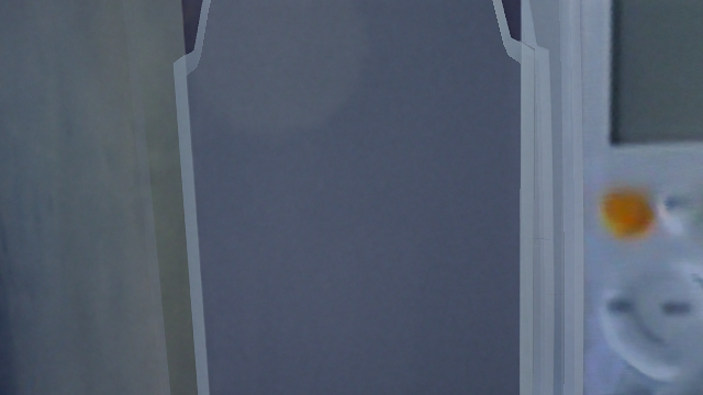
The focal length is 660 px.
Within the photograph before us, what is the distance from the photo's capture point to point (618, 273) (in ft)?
0.49

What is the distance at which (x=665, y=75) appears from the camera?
0.14m

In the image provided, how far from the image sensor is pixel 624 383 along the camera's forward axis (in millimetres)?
154

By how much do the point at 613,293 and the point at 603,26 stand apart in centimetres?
5.9

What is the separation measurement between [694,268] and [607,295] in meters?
0.02

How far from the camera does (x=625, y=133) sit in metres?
0.14

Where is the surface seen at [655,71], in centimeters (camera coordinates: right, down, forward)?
(6.5, -2.7, 14.2)

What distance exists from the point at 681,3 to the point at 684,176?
0.120 feet

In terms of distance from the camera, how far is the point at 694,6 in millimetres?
139

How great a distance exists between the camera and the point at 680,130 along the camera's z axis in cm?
14.4

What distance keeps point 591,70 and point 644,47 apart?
0.01 m

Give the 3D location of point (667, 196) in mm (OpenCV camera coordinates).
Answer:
(70, 0, 146)

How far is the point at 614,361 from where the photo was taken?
0.15 meters

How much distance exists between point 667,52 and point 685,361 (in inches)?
2.76

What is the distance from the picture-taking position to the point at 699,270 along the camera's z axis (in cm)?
14.8

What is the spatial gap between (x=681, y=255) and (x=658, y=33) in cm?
4.9

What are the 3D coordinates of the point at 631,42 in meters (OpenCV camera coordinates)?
(0.060, -0.033, 0.142)

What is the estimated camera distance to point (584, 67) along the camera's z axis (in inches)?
5.63
